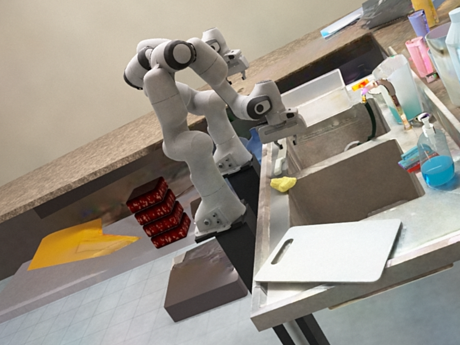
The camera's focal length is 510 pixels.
What gripper opening do I need for the soap dispenser bottle located at (444, 166)?
A. 0.09 m
B. 0.14 m

A.

Tell me the distance between the camera and the white cutting board located at (308, 262).
A. 5.35 m
B. 2.80 m
C. 10.21 m
D. 1.47 m

D.

I want to know how far the soap dispenser bottle located at (444, 166) is from the camera.
A. 2.11 m
B. 1.47 m

B.

